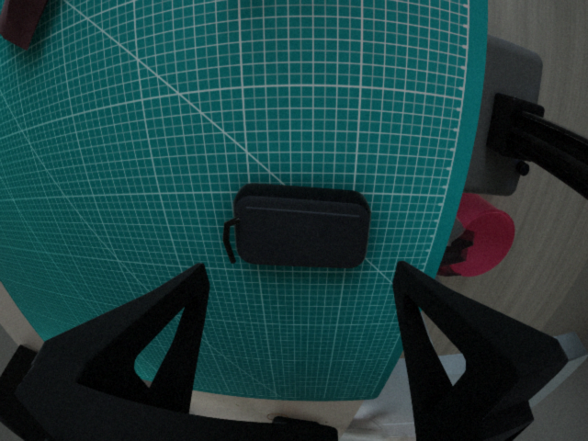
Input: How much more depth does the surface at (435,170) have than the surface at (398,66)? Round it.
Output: By about 1in.
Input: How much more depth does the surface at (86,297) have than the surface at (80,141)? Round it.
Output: By about 3in.
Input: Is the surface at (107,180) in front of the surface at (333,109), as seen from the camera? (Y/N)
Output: N
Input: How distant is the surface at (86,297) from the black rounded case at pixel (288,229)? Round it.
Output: I'd say 8in.
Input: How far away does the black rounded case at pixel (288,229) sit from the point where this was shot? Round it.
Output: That's 5in.
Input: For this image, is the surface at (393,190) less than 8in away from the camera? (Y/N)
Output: Y
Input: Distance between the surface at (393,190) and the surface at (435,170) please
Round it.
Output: 1in
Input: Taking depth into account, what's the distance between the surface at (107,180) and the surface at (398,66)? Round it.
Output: Around 6in, point to point.
